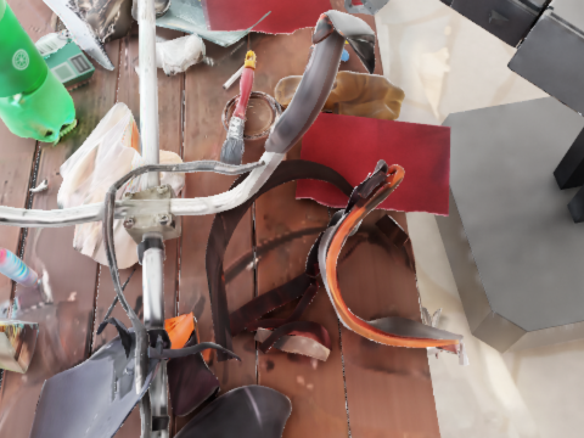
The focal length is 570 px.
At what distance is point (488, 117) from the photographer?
1.51m

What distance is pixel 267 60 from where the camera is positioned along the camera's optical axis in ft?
3.16

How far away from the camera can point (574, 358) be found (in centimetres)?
144.9

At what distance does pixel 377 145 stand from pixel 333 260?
0.814 ft

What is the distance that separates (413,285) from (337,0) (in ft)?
1.77

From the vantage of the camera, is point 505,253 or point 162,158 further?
point 505,253

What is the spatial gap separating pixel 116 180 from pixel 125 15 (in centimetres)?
40.1

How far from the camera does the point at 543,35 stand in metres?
0.65

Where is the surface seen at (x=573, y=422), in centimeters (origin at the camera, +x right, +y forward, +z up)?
(69.1, 138.3, -50.0)

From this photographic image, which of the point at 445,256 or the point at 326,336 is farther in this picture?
the point at 445,256

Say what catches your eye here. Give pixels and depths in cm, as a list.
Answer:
- pouch (16, 343): 70.0 cm
- paint brush (231, 146): 74.6 cm
- grass trimmer (151, 209): 70.2 cm
- white crumpled tissue (173, 60): 92.8 cm

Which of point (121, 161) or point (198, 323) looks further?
point (198, 323)

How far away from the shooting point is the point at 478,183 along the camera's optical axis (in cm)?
142.1

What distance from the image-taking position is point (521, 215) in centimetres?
137.3

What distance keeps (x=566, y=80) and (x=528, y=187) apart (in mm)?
788

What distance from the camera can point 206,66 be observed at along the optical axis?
3.164 ft

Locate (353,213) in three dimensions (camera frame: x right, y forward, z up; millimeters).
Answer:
(75, 697, 7)

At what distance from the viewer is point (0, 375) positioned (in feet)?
2.50
